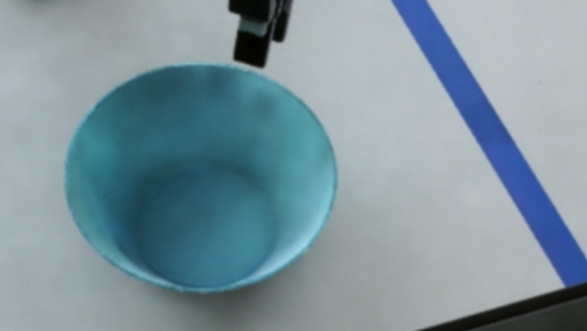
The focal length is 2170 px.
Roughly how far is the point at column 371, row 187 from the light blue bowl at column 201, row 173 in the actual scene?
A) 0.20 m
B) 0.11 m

B) 0.11 m

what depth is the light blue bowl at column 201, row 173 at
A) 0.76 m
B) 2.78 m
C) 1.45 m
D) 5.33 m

C) 1.45 m

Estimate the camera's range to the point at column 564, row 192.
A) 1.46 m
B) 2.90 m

A) 1.46 m

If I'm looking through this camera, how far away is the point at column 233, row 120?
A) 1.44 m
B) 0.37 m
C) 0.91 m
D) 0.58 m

A) 1.44 m

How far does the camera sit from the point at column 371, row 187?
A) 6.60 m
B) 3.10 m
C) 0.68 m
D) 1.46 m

D) 1.46 m

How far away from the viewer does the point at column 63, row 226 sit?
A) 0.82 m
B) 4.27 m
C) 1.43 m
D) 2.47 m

C) 1.43 m

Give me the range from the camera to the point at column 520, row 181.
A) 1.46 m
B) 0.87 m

A) 1.46 m

